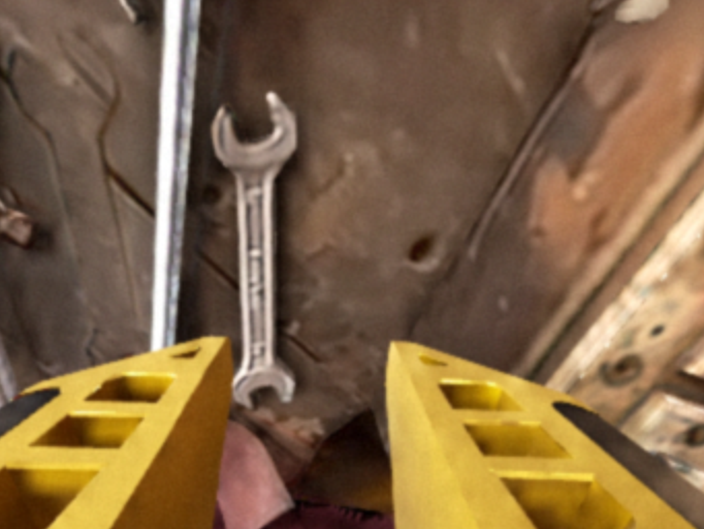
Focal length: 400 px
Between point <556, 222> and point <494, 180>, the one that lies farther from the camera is point <494, 180>.
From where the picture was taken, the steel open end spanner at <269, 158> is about 10.5 centimeters away.
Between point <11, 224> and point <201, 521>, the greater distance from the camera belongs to point <11, 224>.
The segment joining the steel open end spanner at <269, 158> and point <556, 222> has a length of 7.2 centimeters.
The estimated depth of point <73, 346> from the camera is 12.9 centimeters.
